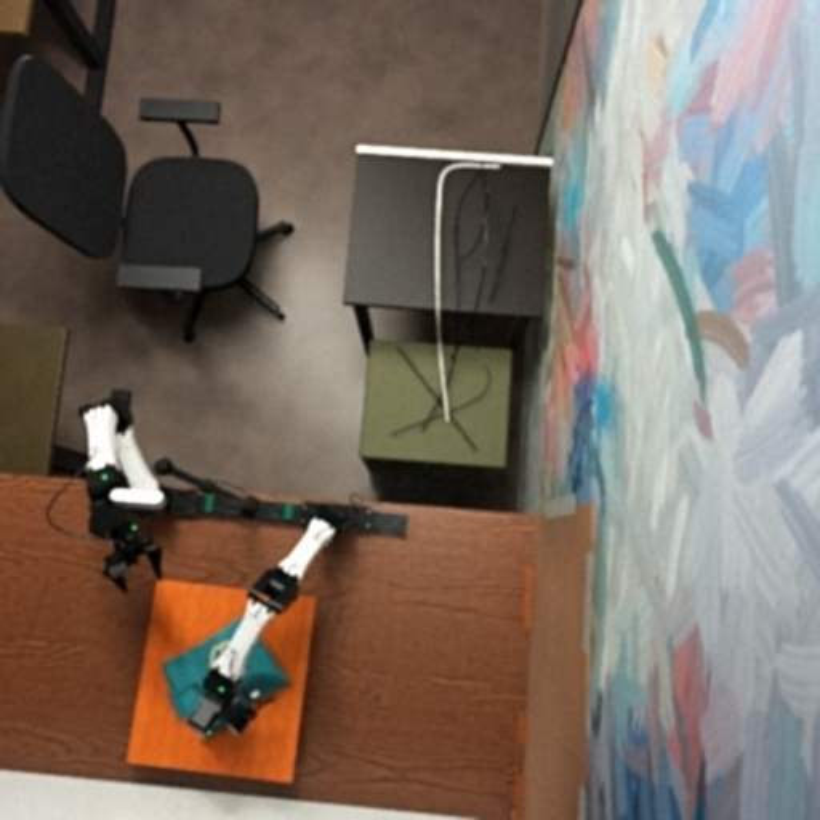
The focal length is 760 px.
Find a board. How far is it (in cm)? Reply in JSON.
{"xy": [164, 735], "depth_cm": 199.9}
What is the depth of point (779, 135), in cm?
83.9
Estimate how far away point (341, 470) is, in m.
2.96
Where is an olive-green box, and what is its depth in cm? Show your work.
Location: (418, 455)
Endpoints: (363, 405), (509, 416)
Span in pixels = √((509 - 363)² + (416 - 405)²) = 146 px
True span ≈ 47.7 cm
Distance from the camera = focal length × true span / span in pixels = 760 × 47.7 / 146 = 248.3 cm
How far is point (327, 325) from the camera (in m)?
3.07
